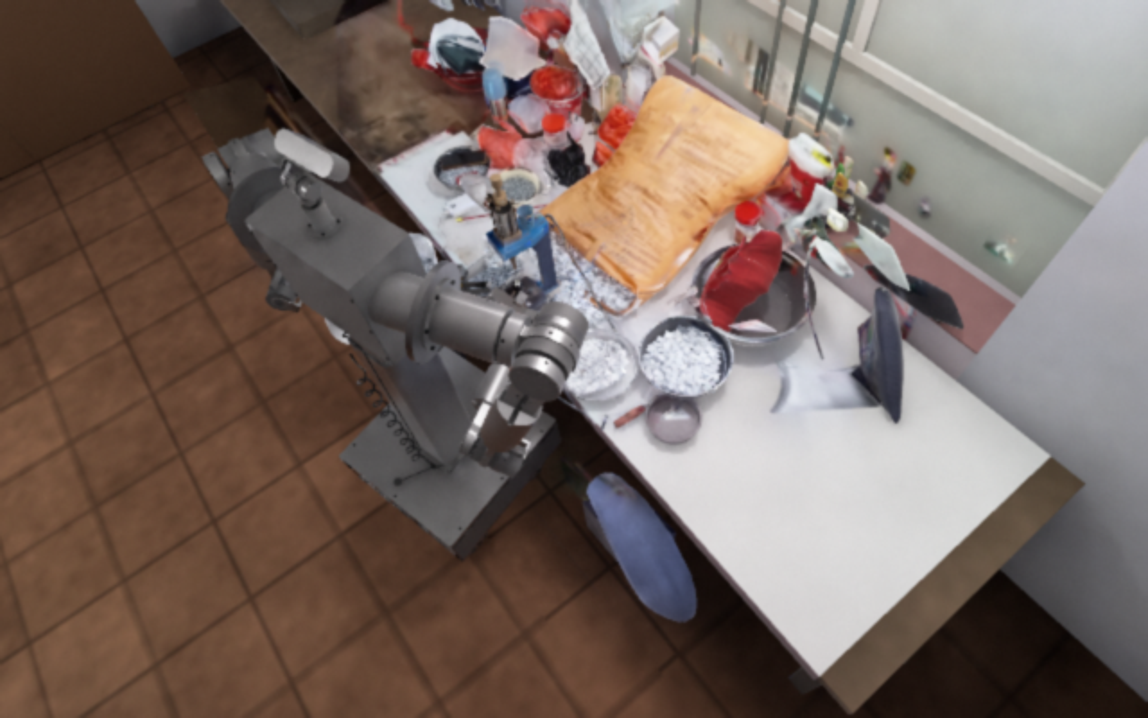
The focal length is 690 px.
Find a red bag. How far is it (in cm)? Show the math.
Location: (723, 300)
Opposite edges: (703, 317), (780, 236)
Span in the image = √((780 - 703)² + (317 - 236)²) = 112 px
Physical span ≈ 31.2 cm
Depth = focal length · physical span / span in the image = 690 · 31.2 / 112 = 192.2 cm
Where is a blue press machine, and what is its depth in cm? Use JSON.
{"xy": [531, 236], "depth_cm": 200.8}
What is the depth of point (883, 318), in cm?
182.5
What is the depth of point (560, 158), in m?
2.504
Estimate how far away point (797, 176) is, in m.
2.133
